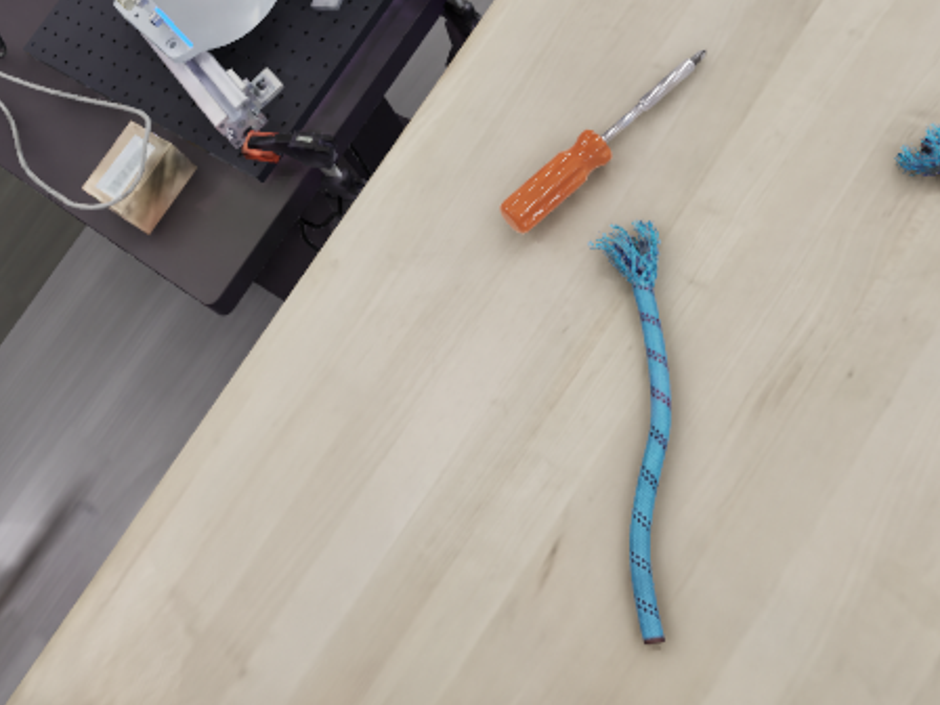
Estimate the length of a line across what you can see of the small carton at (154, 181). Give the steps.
Actual span: about 9.3 cm
Edges: (128, 222), (176, 147)
Apparent span = sqrt((176 - 128)^2 + (222 - 147)^2) = 89 px
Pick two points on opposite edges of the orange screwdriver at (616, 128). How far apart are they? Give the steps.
Actual span: about 19.3 cm
Edges: (508, 223), (706, 50)
Apparent span = sqrt((706 - 508)^2 + (223 - 50)^2) = 263 px
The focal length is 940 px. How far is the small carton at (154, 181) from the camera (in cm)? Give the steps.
Distance from the camera = focal length * actual span / apparent span = 940 * 9.3 / 89 = 98.2 cm
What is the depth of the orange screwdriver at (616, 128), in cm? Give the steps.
Distance from the camera = focal length * actual span / apparent span = 940 * 19.3 / 263 = 69.0 cm
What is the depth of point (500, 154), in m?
0.722
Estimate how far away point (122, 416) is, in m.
1.872
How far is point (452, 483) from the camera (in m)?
0.645
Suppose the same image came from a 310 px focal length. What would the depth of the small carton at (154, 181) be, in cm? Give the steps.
Distance from the camera = focal length * actual span / apparent span = 310 * 9.3 / 89 = 32.4 cm
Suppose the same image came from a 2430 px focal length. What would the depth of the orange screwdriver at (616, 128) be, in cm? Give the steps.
Distance from the camera = focal length * actual span / apparent span = 2430 * 19.3 / 263 = 178.3 cm
